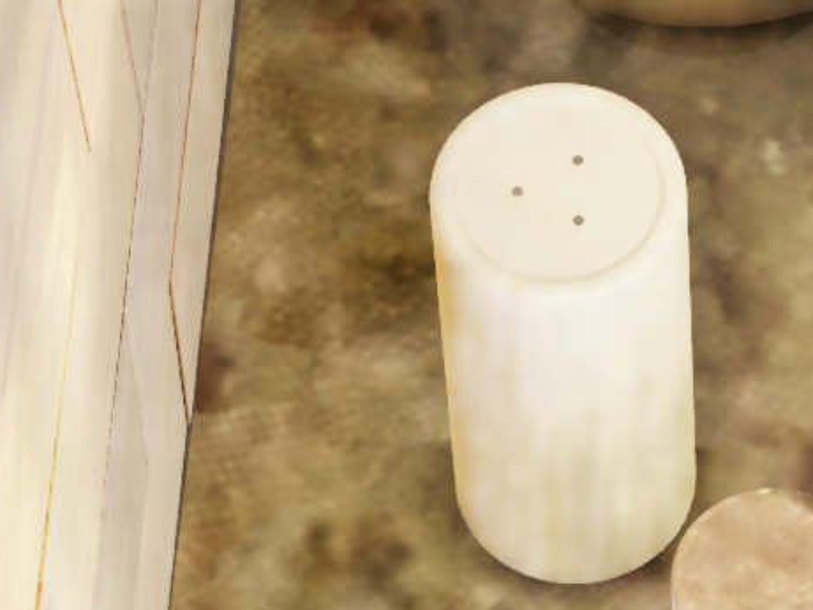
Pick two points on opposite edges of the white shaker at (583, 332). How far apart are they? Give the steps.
Real size ≈ 3.7 cm
Opposite edges: (442, 337), (691, 329)
Size in pixels = √((691 - 442)² + (337 - 329)²) = 249 px
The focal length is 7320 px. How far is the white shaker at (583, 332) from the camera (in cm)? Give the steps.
Depth = focal length × real size / size in pixels = 7320 × 3.7 / 249 = 108.8 cm
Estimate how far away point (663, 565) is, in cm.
114.8
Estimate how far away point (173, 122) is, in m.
1.11
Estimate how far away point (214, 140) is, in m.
1.17
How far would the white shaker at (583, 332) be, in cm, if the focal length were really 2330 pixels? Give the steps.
Depth = focal length × real size / size in pixels = 2330 × 3.7 / 249 = 34.6 cm
